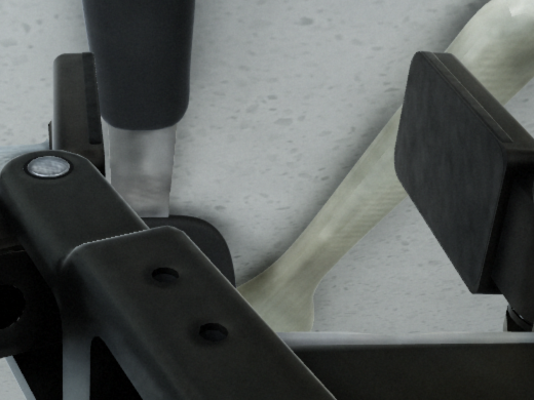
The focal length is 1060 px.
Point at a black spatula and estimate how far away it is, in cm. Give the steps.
Position in the image: (150, 65)
Edges: (86, 35), (192, 27)
Span in the image = √((192 - 86)² + (35 - 27)²) = 106 px
True span ≈ 2.6 cm
Depth = focal length · true span / span in the image = 1060 · 2.6 / 106 = 26.0 cm
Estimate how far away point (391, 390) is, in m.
0.092
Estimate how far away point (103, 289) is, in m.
0.095
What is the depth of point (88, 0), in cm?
24.4
